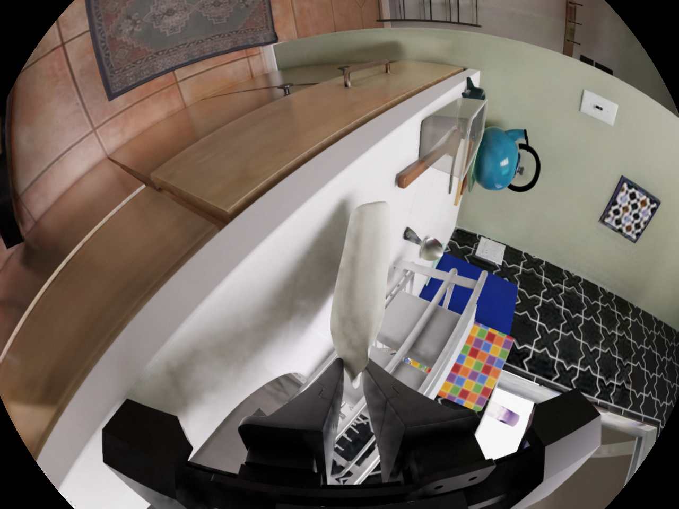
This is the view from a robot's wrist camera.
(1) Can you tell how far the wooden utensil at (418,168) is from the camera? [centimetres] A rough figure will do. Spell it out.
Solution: twenty-six centimetres
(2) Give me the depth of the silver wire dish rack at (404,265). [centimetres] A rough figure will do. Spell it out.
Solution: thirty-four centimetres
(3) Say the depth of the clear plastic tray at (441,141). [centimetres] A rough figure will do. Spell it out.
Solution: twenty-five centimetres
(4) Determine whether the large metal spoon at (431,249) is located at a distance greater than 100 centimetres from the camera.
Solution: no
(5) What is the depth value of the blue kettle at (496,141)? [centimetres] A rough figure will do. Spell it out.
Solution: fifty-five centimetres
